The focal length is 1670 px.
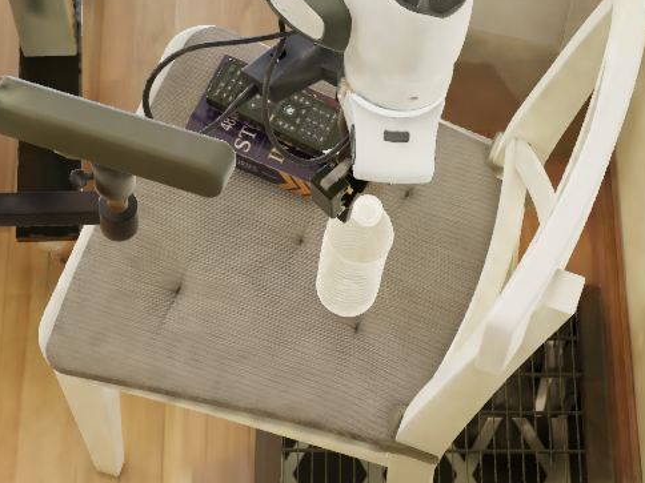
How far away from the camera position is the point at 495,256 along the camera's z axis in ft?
5.463

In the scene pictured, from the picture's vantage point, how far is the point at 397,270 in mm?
1727

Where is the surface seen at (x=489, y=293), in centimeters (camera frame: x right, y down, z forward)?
(16.5, 5.1, 165.0)

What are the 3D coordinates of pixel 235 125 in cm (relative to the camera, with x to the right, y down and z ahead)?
(-9.2, -12.2, 176.1)

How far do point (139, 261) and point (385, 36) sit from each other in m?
0.568

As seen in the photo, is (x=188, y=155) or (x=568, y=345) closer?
(x=188, y=155)

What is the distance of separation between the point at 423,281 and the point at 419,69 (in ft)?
1.608

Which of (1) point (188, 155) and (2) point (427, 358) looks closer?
(1) point (188, 155)

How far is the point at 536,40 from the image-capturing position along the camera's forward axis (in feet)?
6.733

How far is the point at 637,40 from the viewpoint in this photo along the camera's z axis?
1333 mm

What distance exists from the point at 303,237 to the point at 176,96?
0.714ft

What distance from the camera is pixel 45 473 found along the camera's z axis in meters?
2.141

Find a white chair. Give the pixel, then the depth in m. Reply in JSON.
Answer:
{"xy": [540, 285], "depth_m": 1.243}

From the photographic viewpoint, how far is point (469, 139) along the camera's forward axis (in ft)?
5.905

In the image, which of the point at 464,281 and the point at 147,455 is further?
the point at 147,455

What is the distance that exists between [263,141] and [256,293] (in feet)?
0.536

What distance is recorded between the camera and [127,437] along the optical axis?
2.162 metres

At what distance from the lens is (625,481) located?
2.128 meters
